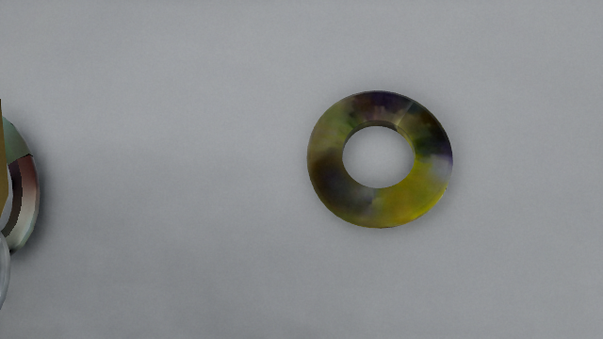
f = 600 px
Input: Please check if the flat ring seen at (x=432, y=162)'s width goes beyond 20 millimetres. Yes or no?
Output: yes
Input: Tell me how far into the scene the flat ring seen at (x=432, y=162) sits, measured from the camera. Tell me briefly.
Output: It's about 147 millimetres away.
